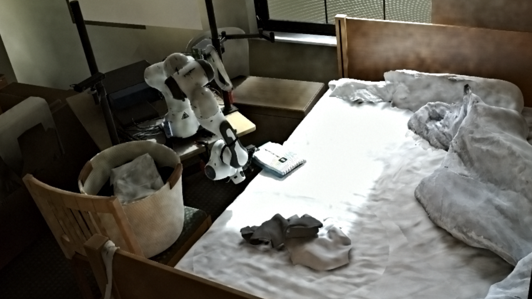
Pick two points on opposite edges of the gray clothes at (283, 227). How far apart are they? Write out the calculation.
Actual size ~ 29.4 cm
Endpoints: (246, 240), (314, 217)
Size in pixels = sqrt((314 - 246)**2 + (240 - 217)**2) = 72 px
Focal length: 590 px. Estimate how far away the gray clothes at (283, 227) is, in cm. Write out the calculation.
Depth = focal length * actual size / size in pixels = 590 * 29.4 / 72 = 240.9 cm
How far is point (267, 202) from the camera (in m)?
2.654
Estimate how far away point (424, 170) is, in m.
2.741
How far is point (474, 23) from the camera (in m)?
3.254
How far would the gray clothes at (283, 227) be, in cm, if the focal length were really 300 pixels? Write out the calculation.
Depth = focal length * actual size / size in pixels = 300 * 29.4 / 72 = 122.5 cm
